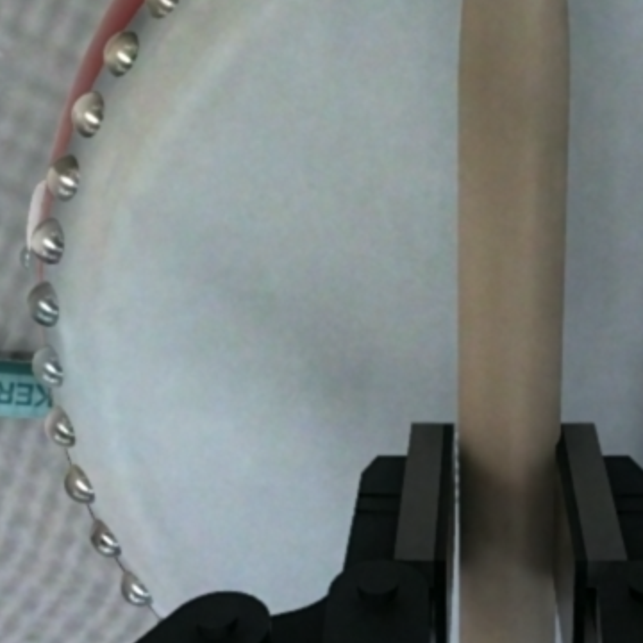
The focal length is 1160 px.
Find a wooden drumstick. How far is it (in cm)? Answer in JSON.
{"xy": [509, 490], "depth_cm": 16.8}
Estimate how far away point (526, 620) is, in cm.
17.5
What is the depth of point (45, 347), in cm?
22.2
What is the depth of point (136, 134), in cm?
20.1
